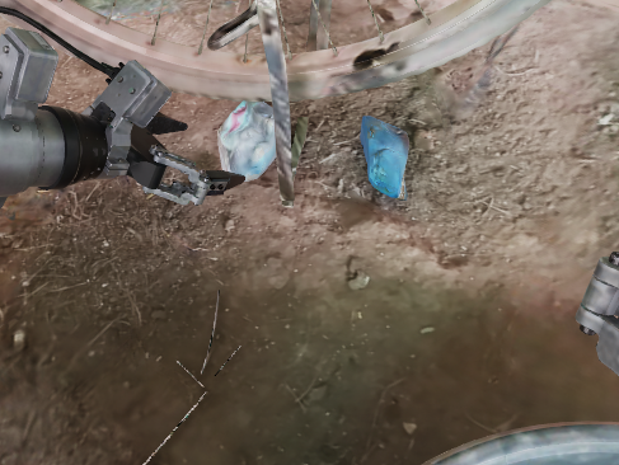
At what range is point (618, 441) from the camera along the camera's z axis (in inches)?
14.88

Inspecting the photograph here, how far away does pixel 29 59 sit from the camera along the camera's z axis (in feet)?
1.407

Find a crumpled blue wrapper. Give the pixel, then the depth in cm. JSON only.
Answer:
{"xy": [390, 156], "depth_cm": 63.9}

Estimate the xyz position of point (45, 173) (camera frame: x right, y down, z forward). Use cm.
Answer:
(-20.7, -4.7, 48.4)

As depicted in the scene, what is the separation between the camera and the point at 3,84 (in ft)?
1.451

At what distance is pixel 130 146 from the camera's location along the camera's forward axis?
0.533 metres

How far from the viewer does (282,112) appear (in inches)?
21.15

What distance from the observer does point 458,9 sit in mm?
582

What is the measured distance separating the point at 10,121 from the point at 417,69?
1.216 feet

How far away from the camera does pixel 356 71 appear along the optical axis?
0.632 meters

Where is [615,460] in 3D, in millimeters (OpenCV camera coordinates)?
(175, 131, 382)

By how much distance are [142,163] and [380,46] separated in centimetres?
25.6

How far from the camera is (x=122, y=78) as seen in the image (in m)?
0.527
